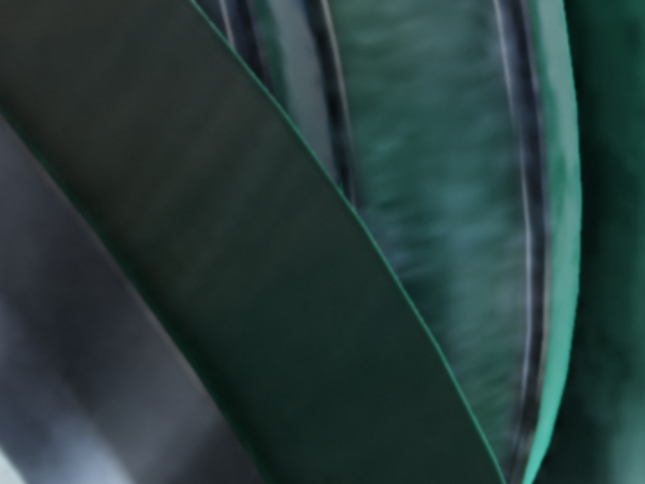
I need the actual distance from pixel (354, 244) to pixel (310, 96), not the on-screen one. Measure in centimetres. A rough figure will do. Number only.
2
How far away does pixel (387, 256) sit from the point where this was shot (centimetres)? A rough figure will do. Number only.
11
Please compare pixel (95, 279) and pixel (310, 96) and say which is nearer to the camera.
pixel (95, 279)
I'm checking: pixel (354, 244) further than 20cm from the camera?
Nope
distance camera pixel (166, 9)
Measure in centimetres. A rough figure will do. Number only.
9
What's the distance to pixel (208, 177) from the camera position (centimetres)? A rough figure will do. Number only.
9
